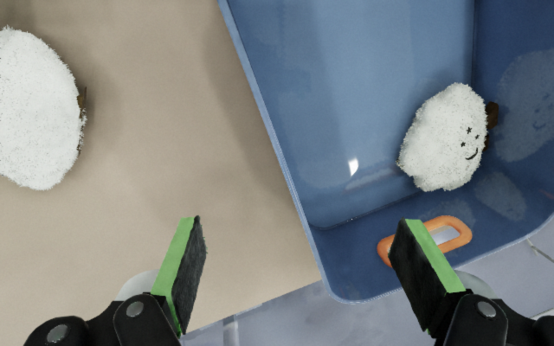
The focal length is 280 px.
Q: How far into the scene is the spot at x=244, y=14, counting from the camera? Use a full sentence.
A: Judging by eye, the spot at x=244, y=14 is 0.19 m from the camera.
Q: Looking at this photo, is the spot at x=301, y=212 farther from the camera than the spot at x=421, y=52? Return a boolean.
A: False
Q: What is the depth value of the spot at x=332, y=281? Use a full sentence.
A: The depth of the spot at x=332, y=281 is 0.23 m.
Q: how far the spot at x=53, y=216 from the spot at x=506, y=144
Use a full sentence.
A: Measured point to point, the spot at x=53, y=216 and the spot at x=506, y=144 are 0.40 m apart.
Q: Find the depth of the spot at x=53, y=216. Use a full sentence.
A: Seen from the camera, the spot at x=53, y=216 lies at a depth of 0.24 m.
